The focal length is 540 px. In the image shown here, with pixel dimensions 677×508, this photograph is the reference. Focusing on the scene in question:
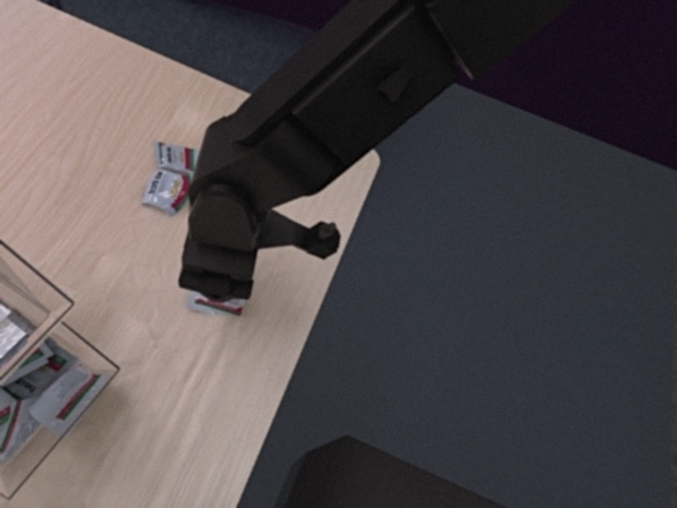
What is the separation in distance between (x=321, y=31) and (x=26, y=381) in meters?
0.447

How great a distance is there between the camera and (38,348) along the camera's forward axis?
21.50 inches

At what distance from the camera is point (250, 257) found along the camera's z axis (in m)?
0.493

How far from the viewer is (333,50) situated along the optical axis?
0.348 m

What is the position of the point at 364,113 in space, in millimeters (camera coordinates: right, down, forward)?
(18, -96, 368)

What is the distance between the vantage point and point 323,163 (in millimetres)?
396

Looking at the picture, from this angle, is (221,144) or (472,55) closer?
(472,55)

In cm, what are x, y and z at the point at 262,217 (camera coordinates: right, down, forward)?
(-6.5, -3.1, 46.1)

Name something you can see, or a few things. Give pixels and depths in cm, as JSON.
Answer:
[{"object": "striped sachet", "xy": [173, 197], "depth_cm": 67.3}]

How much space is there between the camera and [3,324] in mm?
418

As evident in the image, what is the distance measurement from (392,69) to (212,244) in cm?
23.3

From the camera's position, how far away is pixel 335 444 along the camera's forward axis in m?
1.047

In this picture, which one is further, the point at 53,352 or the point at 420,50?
the point at 53,352

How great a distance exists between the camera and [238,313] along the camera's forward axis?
0.632 meters

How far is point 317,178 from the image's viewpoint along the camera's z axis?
398 millimetres

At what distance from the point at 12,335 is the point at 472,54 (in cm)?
39.1

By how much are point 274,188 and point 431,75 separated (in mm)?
137
